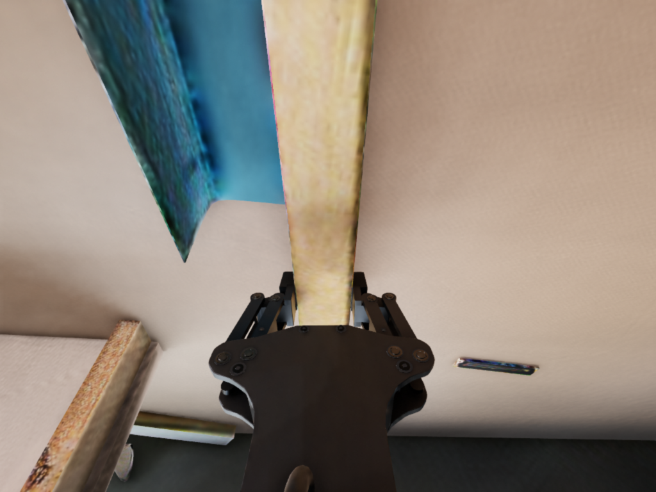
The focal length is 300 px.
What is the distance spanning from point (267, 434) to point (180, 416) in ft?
1.49

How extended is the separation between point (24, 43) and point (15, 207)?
108mm

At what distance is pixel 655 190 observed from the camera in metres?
0.18

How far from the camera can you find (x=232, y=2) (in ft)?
0.39

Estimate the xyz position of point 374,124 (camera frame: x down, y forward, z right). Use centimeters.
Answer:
(-6.3, 15.5, 2.4)

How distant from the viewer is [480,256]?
22.2 centimetres

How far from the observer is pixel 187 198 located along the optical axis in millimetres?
147

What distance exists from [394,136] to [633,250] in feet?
0.68

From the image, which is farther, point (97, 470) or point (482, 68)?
point (97, 470)

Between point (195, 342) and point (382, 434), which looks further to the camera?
point (195, 342)

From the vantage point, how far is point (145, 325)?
280 mm

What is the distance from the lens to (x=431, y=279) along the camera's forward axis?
240mm

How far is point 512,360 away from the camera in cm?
33.6

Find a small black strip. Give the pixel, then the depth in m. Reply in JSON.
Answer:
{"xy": [514, 369], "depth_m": 0.343}

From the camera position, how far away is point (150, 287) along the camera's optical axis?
9.58 inches

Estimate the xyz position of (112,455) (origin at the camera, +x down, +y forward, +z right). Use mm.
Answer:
(165, 235, -169)

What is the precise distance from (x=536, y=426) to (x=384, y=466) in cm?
57.8

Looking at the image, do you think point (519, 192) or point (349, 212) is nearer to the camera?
point (349, 212)

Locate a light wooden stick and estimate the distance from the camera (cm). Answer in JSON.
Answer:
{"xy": [314, 176], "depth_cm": 12.0}

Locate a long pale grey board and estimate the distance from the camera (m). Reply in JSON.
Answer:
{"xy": [220, 435], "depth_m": 0.457}
